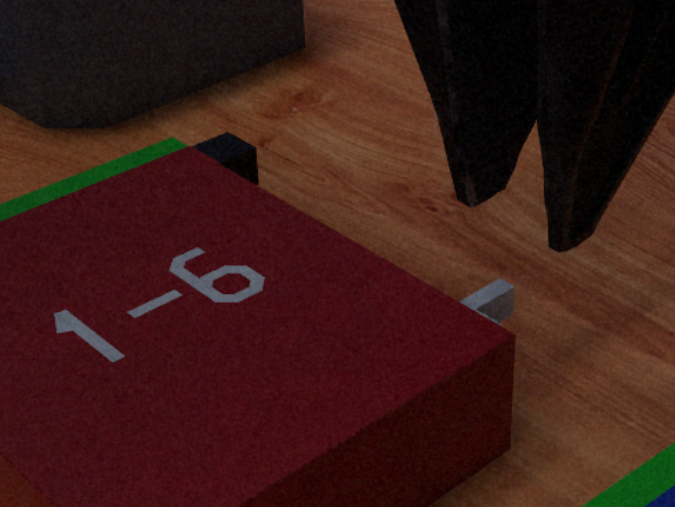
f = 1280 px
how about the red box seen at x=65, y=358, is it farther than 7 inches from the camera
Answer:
Yep.
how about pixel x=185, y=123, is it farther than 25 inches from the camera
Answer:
Nope.
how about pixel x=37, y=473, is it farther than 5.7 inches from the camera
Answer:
Yep.
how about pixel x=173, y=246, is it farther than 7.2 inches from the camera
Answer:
Yep.
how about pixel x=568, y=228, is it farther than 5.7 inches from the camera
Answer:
Yep.
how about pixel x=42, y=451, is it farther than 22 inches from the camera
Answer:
Nope.
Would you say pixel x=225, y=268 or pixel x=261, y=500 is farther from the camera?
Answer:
Pixel x=225, y=268.
